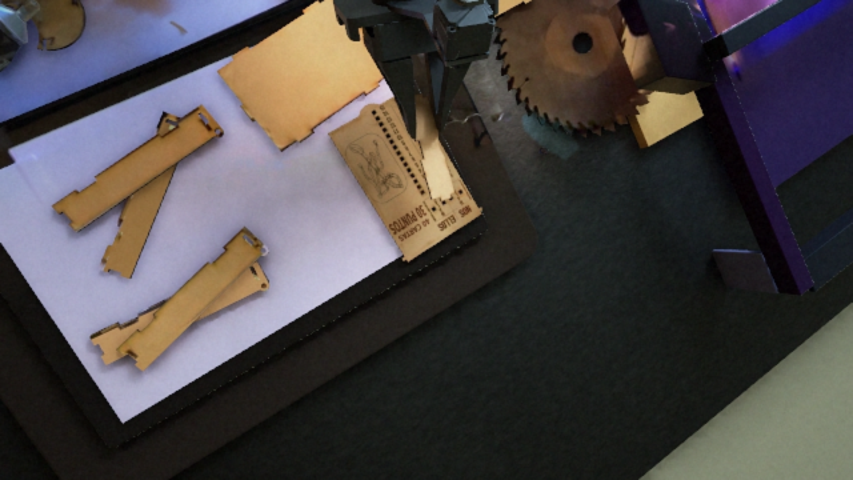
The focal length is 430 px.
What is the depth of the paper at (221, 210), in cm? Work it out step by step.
Real size ≈ 21.8 cm
Endpoints: (149, 89), (289, 322)
Apparent size = sqrt((289 - 149)^2 + (322 - 89)^2) = 272 px
Distance = focal length * real size / apparent size = 430 * 21.8 / 272 = 34.5 cm
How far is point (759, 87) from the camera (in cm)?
49.8
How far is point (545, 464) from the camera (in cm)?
46.3
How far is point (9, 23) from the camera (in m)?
0.32
